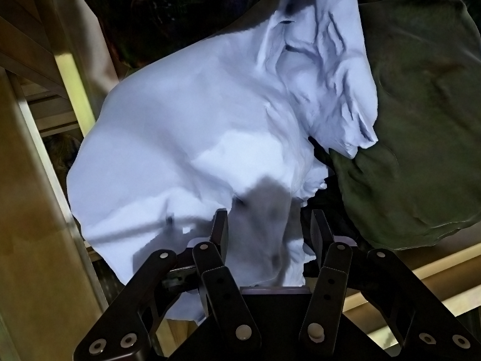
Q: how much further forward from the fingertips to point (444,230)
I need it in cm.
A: About 5.2cm along the axis.
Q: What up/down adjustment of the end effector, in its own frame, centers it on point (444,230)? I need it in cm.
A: Shift 4.6cm down.
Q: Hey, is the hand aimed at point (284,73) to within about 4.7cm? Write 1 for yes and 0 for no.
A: 0
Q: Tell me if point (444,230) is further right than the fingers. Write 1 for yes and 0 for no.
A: 1
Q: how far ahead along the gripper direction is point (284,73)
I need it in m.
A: Roughly 0.137m.
